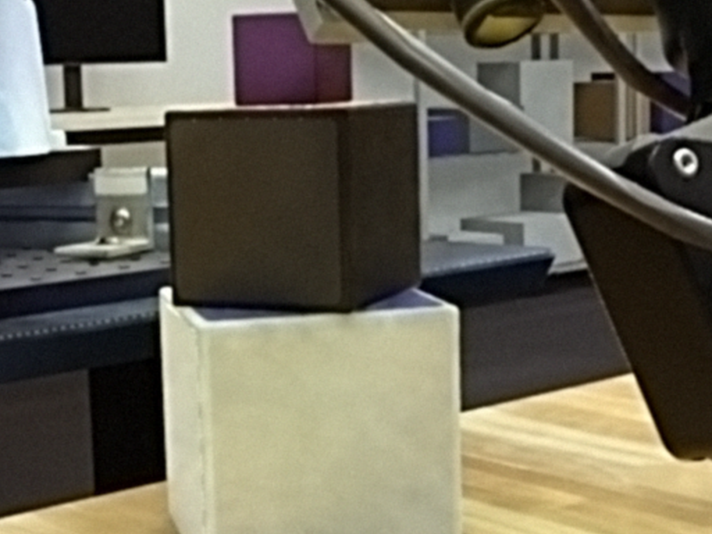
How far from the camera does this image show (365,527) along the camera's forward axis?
1.397 feet

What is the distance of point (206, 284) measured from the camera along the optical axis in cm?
42.9

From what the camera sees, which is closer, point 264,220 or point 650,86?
point 650,86

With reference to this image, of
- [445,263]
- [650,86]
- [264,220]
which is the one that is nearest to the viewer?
[650,86]

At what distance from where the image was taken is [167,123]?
427 millimetres

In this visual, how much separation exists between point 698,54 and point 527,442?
278 mm

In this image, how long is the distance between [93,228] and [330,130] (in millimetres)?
453

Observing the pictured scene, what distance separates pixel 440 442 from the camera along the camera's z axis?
1.406ft

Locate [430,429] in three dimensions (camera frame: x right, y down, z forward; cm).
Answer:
(2.0, 4.4, 42.7)

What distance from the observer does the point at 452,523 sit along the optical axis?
0.432 metres

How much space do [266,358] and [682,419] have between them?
145 millimetres

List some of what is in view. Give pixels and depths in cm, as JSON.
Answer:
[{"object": "white cube", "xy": [273, 448], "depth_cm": 41.6}]

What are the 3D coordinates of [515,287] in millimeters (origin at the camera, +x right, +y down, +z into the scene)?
(89, 11, 892)

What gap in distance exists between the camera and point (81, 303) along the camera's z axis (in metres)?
0.726

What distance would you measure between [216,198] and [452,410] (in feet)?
0.281

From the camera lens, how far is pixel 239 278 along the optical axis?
42.5cm

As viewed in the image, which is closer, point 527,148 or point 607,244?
point 527,148

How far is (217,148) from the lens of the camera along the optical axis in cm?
42.2
